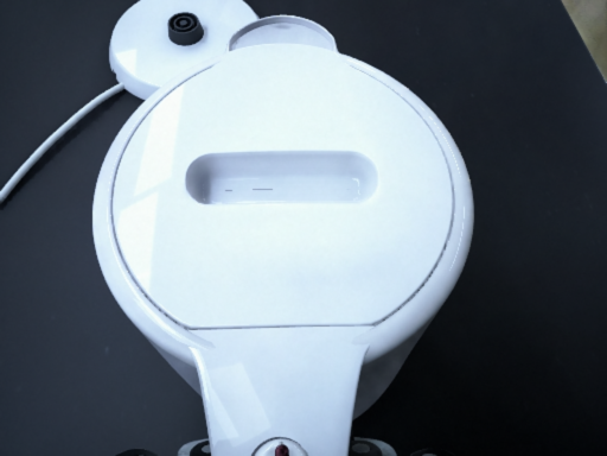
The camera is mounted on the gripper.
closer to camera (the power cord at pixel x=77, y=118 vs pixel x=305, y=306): pixel x=305, y=306
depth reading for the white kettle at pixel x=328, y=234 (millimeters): 151
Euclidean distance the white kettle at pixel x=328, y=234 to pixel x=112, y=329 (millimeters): 228
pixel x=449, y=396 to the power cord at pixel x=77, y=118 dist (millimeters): 338
